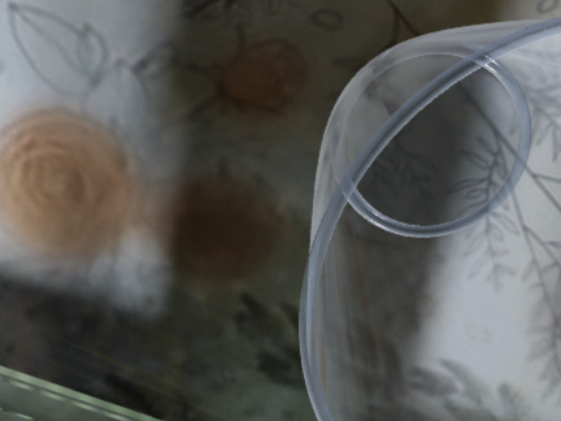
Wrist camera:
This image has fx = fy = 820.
**What's the depth of pixel (303, 396) in this frame?**
22.3 cm.

**Depth of pixel (170, 81) from the viewer?**
19.2 cm.

**how far pixel (230, 133) from pixel (12, 1)**
5.9 cm.

**How far does pixel (338, 76) sit from pixel (170, 81)?**
4.0 cm.

**Estimate the distance between the camera and pixel (338, 76).**
19.5 cm.

